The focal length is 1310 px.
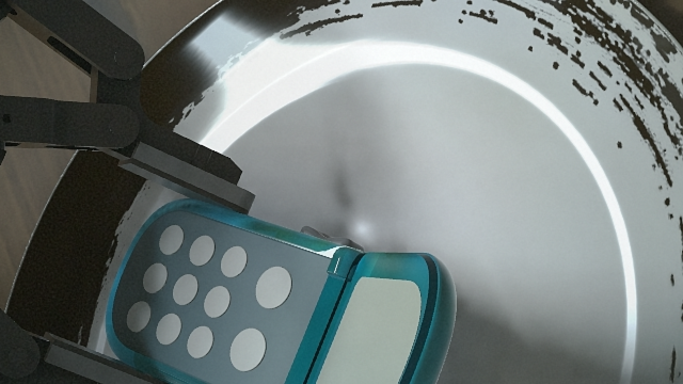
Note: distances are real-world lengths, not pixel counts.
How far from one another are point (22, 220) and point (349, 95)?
0.147 metres

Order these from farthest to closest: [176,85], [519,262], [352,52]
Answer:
[176,85] > [352,52] > [519,262]

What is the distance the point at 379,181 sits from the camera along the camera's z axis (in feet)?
1.291

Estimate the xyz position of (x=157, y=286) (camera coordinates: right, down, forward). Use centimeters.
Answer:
(-5.3, 2.7, 37.7)

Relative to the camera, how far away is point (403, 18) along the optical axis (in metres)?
0.405

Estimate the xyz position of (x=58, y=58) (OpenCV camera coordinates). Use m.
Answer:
(-0.110, -0.052, 0.506)

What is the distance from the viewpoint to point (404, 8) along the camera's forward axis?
0.405 meters

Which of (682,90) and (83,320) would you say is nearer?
(682,90)

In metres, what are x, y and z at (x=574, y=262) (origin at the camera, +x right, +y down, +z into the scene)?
(0.062, 0.019, 0.348)

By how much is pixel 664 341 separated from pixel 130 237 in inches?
7.63

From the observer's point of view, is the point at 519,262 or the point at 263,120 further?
the point at 263,120

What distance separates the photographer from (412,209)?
1.257 ft

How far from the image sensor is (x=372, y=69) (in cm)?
40.9

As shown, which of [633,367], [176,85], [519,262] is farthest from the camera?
[176,85]

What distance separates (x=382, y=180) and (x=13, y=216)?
166mm

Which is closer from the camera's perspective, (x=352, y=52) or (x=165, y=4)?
(x=352, y=52)

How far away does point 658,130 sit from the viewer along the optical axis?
34.0 centimetres

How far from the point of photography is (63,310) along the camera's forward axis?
17.47 inches

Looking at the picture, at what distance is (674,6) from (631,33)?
0.066 ft

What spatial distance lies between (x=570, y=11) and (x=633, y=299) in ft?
0.278

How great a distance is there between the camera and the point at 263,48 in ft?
1.421

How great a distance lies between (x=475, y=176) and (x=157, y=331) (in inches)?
3.96

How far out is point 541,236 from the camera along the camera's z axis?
356 mm
